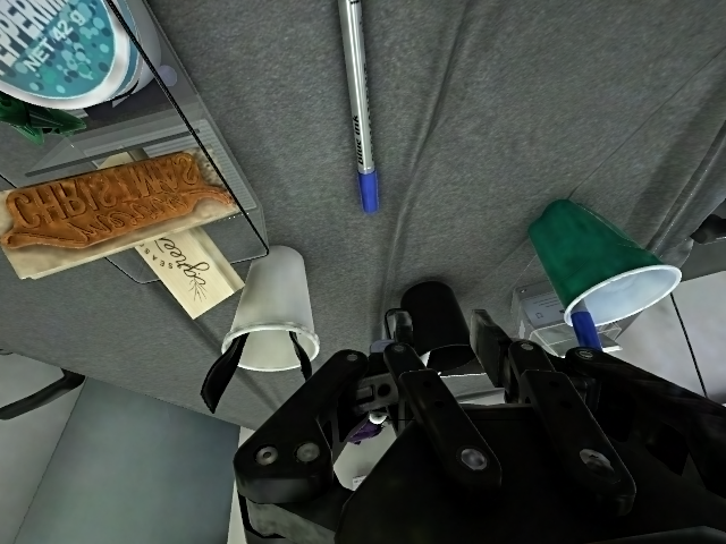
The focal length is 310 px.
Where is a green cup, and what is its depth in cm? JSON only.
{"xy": [592, 265], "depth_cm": 28.4}
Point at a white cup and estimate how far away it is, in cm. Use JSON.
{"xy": [264, 290], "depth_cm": 29.7}
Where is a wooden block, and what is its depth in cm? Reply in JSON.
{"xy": [68, 236], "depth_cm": 19.4}
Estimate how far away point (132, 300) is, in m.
0.388
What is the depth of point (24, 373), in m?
1.373
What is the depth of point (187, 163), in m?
0.222
